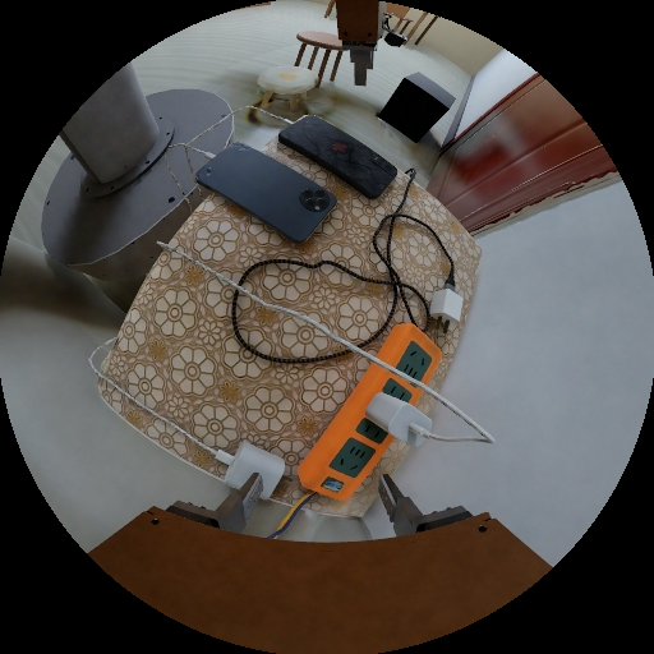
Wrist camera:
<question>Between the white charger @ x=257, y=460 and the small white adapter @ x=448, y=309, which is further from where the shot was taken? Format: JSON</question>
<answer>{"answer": "small white adapter"}</answer>
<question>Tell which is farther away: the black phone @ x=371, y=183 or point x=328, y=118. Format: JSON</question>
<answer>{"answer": "point x=328, y=118"}</answer>
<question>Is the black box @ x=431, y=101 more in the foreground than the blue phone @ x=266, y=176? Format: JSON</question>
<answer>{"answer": false}</answer>
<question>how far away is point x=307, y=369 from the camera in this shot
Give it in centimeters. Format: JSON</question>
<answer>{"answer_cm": 20.6}</answer>
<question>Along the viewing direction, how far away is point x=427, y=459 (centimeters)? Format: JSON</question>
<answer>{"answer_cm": 22.1}</answer>
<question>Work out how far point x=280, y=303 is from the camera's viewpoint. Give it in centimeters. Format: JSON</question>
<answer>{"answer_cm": 20.2}</answer>
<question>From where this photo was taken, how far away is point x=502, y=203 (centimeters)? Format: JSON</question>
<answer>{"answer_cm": 28.8}</answer>
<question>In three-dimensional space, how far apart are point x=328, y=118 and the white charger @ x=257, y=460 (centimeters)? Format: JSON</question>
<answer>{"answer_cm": 124.6}</answer>
